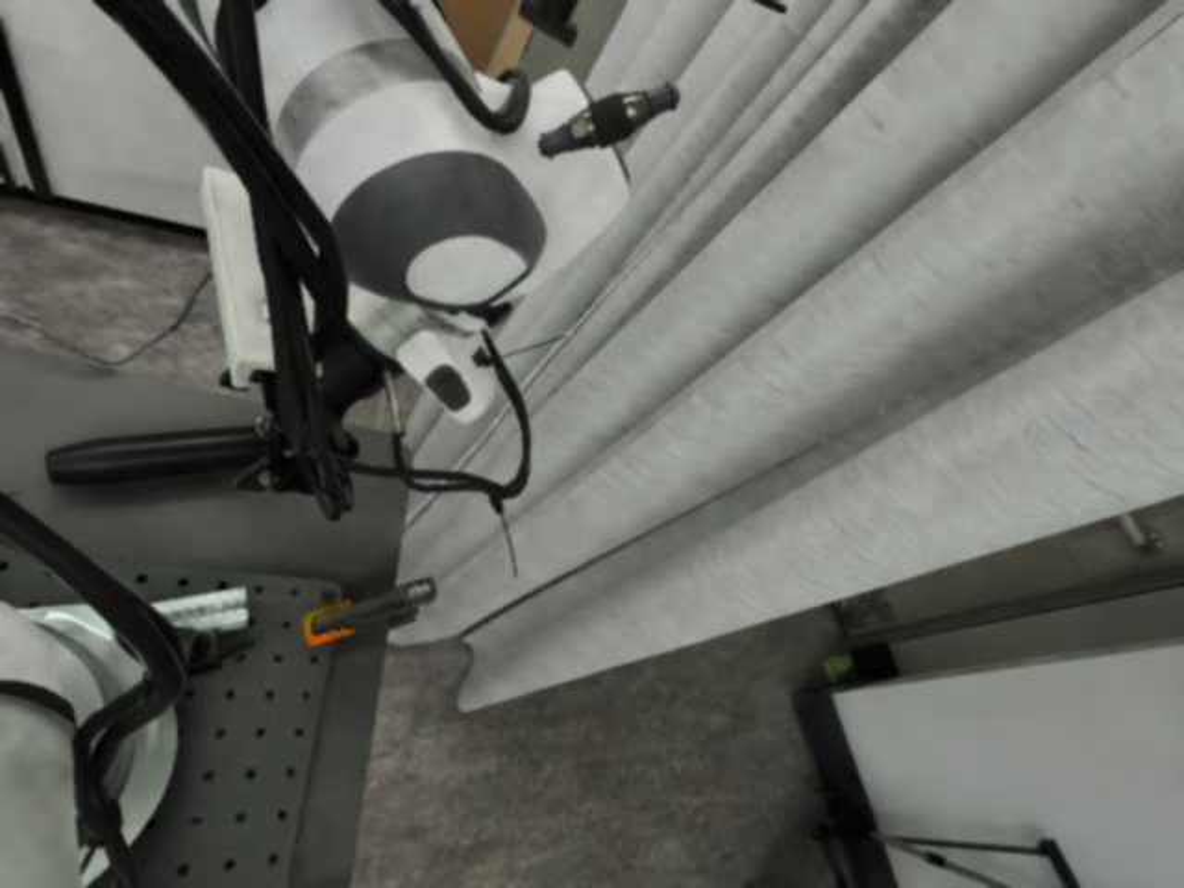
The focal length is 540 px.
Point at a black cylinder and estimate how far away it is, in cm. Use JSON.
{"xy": [195, 452], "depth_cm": 43.3}
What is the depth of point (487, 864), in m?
1.154
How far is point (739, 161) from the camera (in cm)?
40.2
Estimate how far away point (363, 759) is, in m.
0.427
